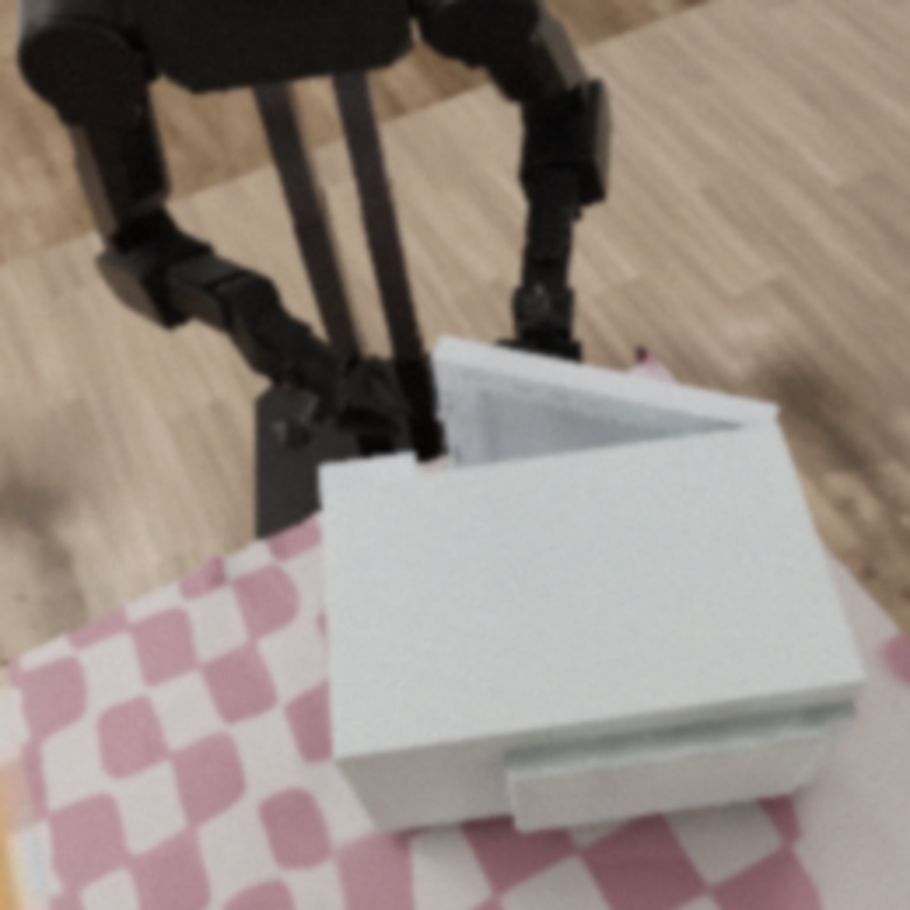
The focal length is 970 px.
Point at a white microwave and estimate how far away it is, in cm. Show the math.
Position in the image: (621, 565)
Endpoints: (326, 592), (829, 568)
Size in the image = sqrt((829 - 326)^2 + (592 - 568)^2) = 504 px
Actual size ≈ 44.8 cm
Depth = focal length * actual size / size in the image = 970 * 44.8 / 504 = 86.2 cm
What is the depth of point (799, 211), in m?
2.521
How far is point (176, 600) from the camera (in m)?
1.178
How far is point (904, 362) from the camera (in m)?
2.252
